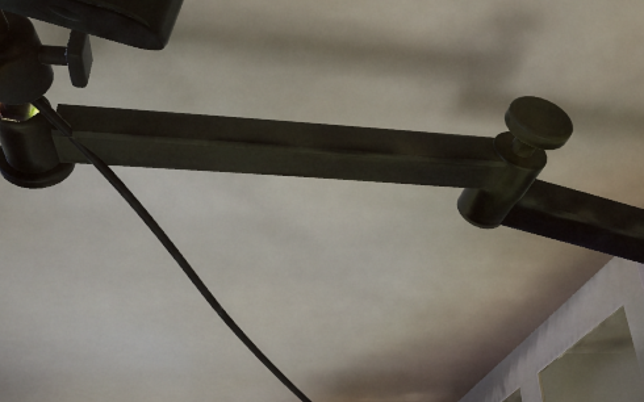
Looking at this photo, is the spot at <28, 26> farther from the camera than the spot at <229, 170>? no
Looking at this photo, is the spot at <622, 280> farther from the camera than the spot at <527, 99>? yes
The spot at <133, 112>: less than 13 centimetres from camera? no
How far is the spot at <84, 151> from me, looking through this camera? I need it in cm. About 26.9 centimetres from the camera.
